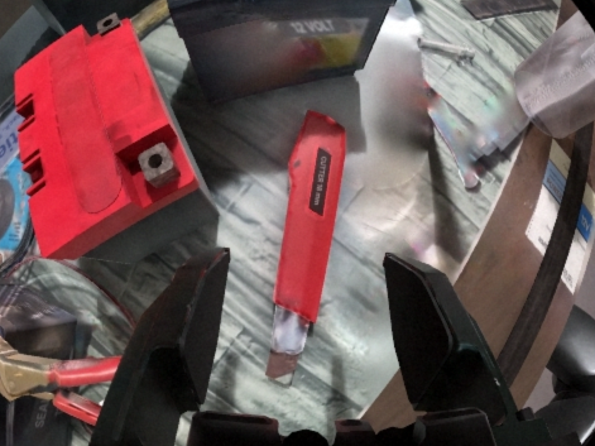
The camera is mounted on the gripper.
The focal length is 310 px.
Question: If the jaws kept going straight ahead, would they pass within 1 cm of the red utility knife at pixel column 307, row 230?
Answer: no

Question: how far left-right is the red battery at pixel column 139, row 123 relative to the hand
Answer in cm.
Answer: left: 6.5 cm

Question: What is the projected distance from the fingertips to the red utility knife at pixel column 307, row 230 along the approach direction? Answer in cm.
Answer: 6.0 cm

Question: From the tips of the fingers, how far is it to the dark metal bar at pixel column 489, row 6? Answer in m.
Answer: 0.362 m

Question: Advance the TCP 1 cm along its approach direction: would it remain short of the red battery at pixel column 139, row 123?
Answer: yes

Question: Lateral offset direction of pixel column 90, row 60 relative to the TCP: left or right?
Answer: left

